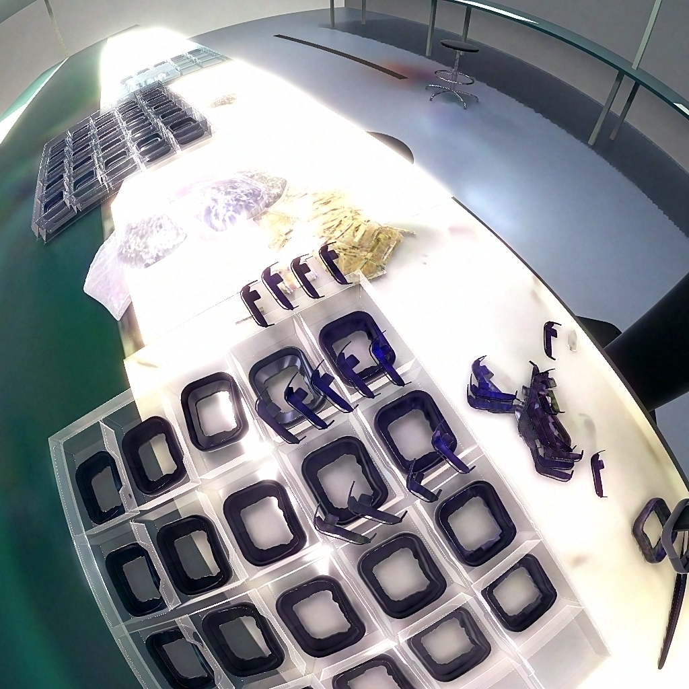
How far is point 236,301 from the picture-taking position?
0.289 meters

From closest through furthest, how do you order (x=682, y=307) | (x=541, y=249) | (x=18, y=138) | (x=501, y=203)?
(x=682, y=307)
(x=18, y=138)
(x=541, y=249)
(x=501, y=203)

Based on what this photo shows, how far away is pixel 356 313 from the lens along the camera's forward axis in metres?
0.263

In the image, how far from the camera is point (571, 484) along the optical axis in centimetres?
21.1

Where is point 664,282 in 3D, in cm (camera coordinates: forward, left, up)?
(129.9, -179.3, 34.5)

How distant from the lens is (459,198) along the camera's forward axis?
1.498m

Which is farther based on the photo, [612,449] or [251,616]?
[612,449]

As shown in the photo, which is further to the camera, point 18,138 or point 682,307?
point 18,138

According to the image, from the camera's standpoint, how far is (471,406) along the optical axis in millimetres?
239

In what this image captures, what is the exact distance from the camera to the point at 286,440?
0.207 metres

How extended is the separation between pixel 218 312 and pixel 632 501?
1.319ft

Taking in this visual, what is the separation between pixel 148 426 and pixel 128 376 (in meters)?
0.058

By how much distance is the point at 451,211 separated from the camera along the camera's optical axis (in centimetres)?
34.0

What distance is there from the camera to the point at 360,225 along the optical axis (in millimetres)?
317

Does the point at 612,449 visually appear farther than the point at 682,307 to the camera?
No

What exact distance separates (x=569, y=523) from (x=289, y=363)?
9.94 inches

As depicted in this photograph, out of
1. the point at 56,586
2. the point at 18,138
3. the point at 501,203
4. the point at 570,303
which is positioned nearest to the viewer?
the point at 56,586

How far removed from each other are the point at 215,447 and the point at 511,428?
21.8 cm

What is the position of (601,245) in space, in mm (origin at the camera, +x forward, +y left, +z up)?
(1392, -1354, 519)

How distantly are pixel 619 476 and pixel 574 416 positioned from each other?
0.071 m

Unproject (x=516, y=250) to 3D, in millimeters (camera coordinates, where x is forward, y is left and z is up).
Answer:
(1348, -763, 417)

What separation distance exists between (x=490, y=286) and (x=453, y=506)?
195 mm

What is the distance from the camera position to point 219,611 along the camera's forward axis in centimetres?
16.4
